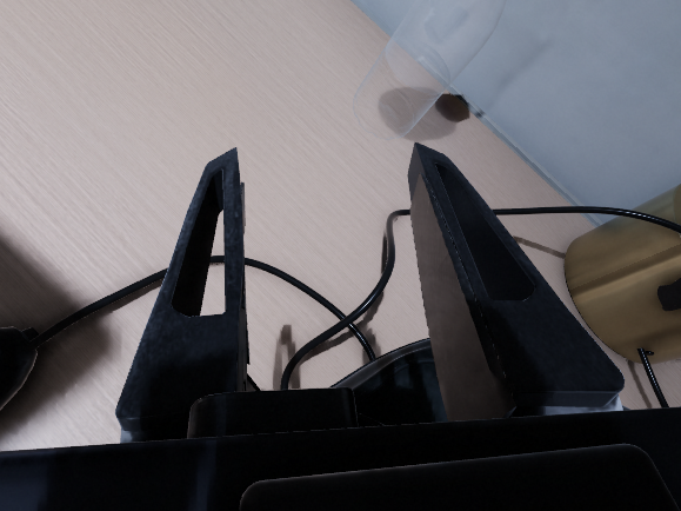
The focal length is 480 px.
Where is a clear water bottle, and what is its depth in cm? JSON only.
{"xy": [456, 33], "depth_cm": 31.7}
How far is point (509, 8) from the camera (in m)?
0.414
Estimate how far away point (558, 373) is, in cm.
6.6
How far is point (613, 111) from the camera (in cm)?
40.8
